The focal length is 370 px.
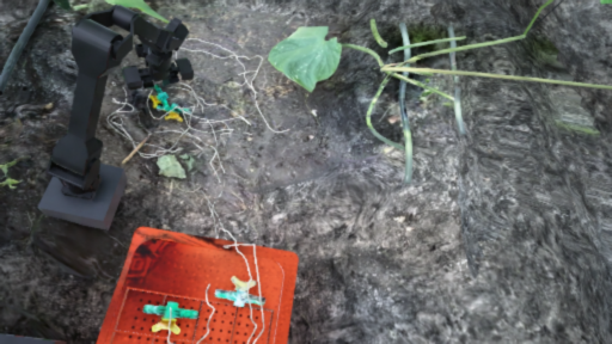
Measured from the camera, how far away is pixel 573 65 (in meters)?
1.48

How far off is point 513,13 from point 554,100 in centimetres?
34.0

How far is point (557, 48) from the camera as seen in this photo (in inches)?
58.45

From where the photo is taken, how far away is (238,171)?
1.11 meters

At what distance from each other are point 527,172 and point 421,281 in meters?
0.43

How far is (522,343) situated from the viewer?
32.12 inches

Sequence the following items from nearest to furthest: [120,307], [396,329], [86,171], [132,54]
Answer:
[120,307] → [86,171] → [396,329] → [132,54]

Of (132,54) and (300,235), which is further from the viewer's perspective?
(132,54)

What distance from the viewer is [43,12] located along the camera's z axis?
102.8 centimetres

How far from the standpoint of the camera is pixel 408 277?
916mm

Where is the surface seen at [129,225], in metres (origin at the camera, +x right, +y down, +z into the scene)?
(-0.470, 0.142, 0.985)

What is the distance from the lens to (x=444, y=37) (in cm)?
114.1

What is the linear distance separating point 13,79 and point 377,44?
3.386ft

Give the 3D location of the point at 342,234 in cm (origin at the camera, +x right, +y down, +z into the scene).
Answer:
(10.1, 17.4, 102.7)

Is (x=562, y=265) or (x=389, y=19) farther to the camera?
(x=389, y=19)

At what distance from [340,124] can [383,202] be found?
0.26 meters

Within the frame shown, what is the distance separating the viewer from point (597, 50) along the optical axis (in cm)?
152.8
